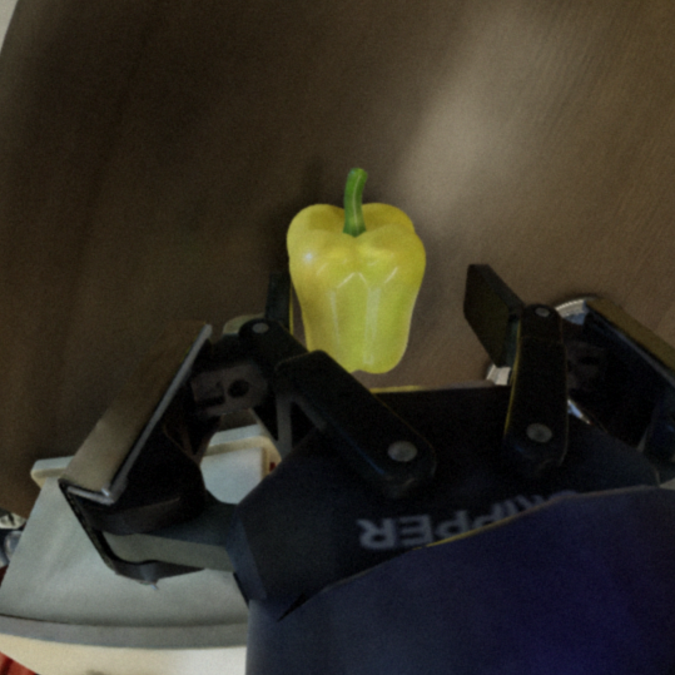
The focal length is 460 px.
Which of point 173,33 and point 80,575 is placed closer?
point 173,33

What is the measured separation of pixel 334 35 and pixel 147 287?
4.80 inches

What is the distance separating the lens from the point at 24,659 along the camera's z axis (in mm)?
147

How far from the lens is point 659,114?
0.158m

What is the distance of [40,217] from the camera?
153mm

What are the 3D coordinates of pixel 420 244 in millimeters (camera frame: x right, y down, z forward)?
(26, -28, 140)

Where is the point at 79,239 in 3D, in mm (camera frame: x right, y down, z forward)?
(-103, -38, 161)

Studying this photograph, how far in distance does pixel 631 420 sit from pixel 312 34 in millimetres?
156

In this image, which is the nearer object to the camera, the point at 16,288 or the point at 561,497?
the point at 561,497

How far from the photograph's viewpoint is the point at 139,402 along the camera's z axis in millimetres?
85

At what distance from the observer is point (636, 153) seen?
0.547ft

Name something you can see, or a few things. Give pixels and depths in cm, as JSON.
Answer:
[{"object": "yellow bell pepper", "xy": [346, 262], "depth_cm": 13.3}]

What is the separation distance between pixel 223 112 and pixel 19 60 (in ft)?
0.279

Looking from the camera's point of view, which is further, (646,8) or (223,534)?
(646,8)

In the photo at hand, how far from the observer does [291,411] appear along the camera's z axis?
9.9cm

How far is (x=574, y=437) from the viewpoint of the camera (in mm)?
84

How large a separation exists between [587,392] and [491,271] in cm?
5.4

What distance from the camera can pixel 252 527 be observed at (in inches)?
2.71
